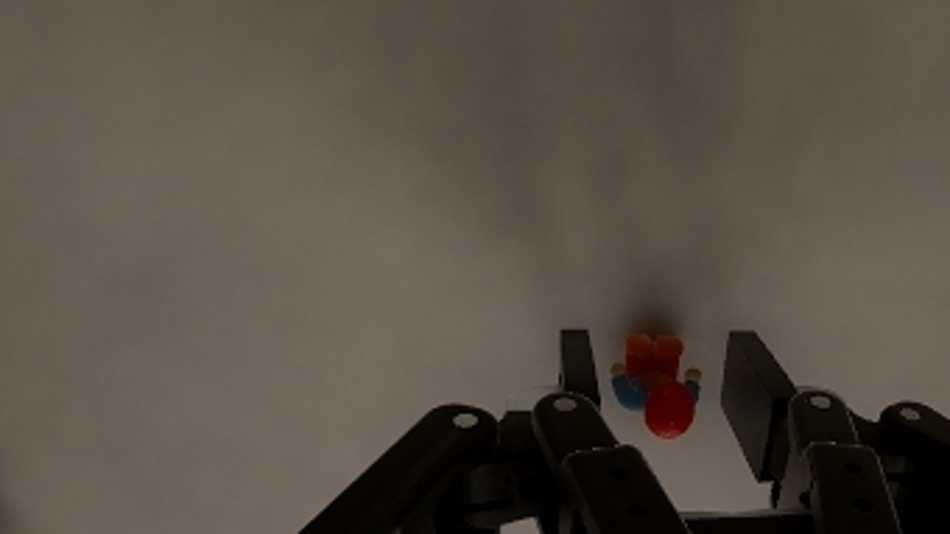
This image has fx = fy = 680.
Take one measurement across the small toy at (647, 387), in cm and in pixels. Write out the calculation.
Physical span ≈ 2.3 cm
Opposite edges: (612, 387), (701, 387)
Apparent span = 701 - 612 = 89 px
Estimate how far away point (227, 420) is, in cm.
19.9
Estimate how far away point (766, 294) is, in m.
0.179
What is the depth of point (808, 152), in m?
0.164
